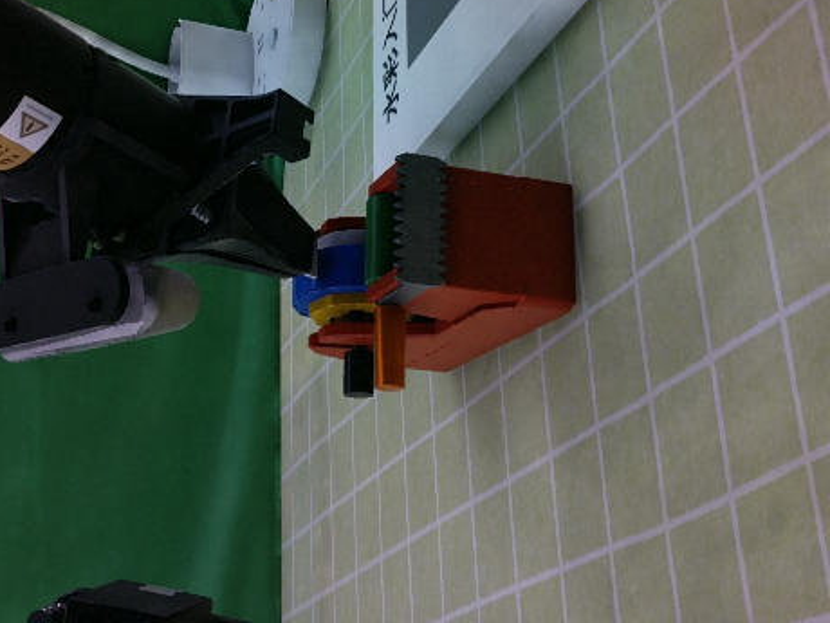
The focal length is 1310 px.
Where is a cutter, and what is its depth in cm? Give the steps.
Location: (423, 208)
Opposite edges: (410, 299), (430, 155)
Size in the image = sqrt((430 - 410)^2 + (299 - 155)^2) = 145 px
Physical size ≈ 5.9 cm
Distance = focal length * physical size / size in the image = 1310 * 5.9 / 145 = 53.3 cm
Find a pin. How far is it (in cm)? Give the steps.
Location: (390, 345)
Opposite edges: (389, 301), (389, 391)
Size in the image = 391 - 301 = 90 px
Physical size ≈ 3.7 cm
Distance = focal length * physical size / size in the image = 1310 * 3.7 / 90 = 53.9 cm
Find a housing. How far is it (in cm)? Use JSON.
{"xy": [495, 288], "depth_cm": 53.3}
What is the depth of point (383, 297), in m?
0.540
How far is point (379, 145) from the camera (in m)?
0.748
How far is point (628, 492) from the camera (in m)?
0.492
